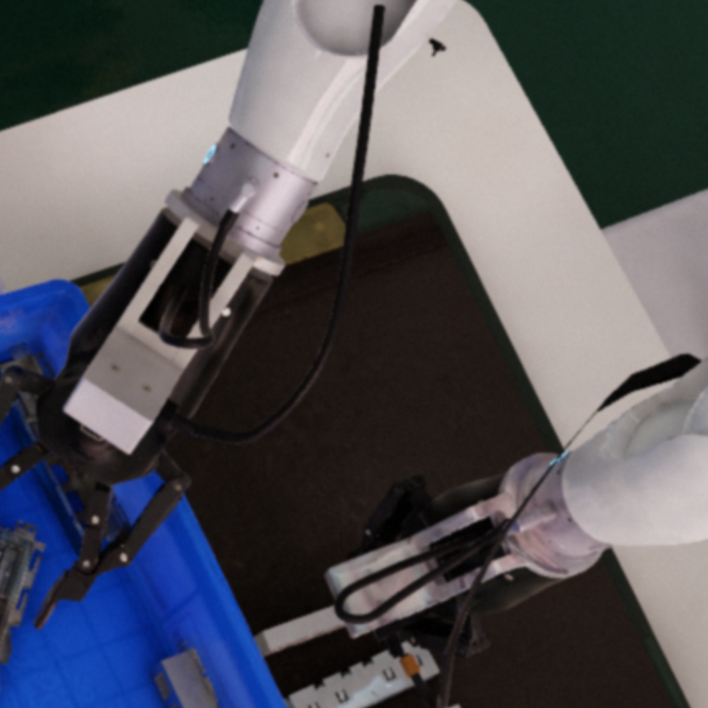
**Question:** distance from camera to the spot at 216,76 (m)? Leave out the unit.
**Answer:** 2.07

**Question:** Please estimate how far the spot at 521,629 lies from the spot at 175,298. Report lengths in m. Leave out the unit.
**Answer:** 0.62

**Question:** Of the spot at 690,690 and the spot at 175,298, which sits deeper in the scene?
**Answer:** spot at 690,690

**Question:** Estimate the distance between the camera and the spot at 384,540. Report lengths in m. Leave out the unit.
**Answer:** 1.71

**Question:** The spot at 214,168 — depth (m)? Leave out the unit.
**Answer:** 1.41

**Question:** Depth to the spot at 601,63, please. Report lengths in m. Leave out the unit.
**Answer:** 3.01

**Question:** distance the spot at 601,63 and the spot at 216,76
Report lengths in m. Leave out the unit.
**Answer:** 1.02

